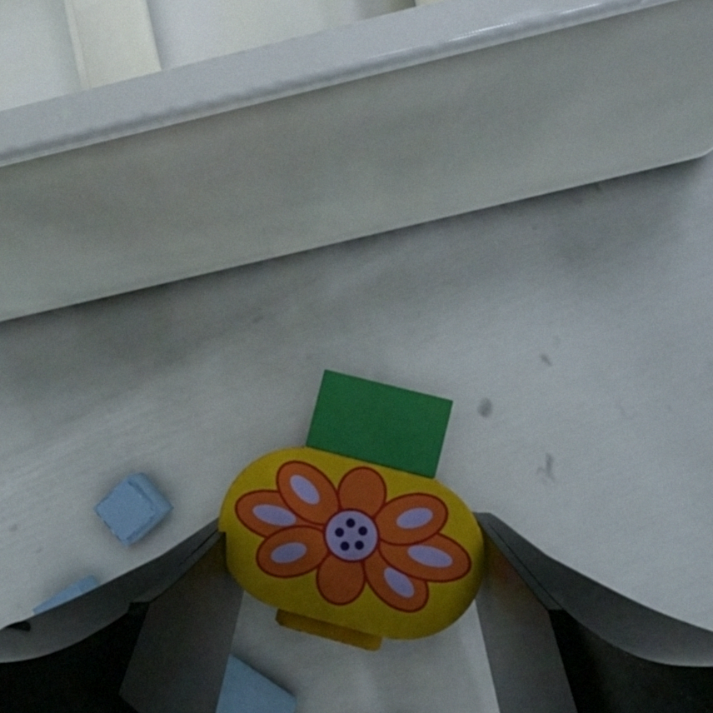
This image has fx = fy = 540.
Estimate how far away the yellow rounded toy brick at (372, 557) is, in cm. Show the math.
True size ≈ 6.3 cm
Edges: (219, 519), (480, 584)
Size in pixels = sqrt((480 - 219)^2 + (584 - 519)^2) = 269 px
Distance from the camera = focal length * true size / size in pixels = 540 * 6.3 / 269 = 12.6 cm
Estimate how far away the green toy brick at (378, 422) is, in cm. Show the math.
True size ≈ 3.2 cm
Edges: (314, 407), (443, 439)
Size in pixels = sqrt((443 - 314)^2 + (439 - 407)^2) = 133 px
Distance from the camera = focal length * true size / size in pixels = 540 * 3.2 / 133 = 13.0 cm
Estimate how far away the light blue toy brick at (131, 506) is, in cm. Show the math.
True size ≈ 1.8 cm
Edges: (114, 487), (151, 528)
Size in pixels = sqrt((151 - 114)^2 + (528 - 487)^2) = 55 px
Distance from the camera = focal length * true size / size in pixels = 540 * 1.8 / 55 = 17.7 cm
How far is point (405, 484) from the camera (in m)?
0.126
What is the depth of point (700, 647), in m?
0.065
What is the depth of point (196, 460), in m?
0.176
